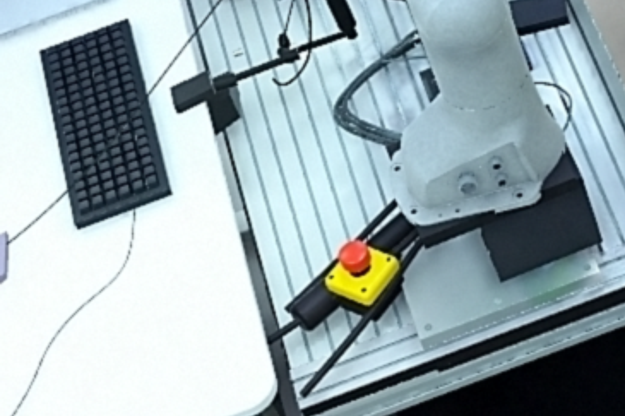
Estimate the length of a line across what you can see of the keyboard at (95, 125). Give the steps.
True size ≈ 13.7 cm
Edge pixels: (56, 135), (152, 111)
Apparent size = √((152 − 56)² + (135 − 111)²) = 99 px
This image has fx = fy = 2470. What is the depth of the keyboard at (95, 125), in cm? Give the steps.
Depth = focal length × true size / apparent size = 2470 × 13.7 / 99 = 341.8 cm
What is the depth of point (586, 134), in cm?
329.8
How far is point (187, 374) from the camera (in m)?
3.070
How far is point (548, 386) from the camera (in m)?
3.683
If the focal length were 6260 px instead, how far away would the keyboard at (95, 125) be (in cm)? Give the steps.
Depth = focal length × true size / apparent size = 6260 × 13.7 / 99 = 866.3 cm
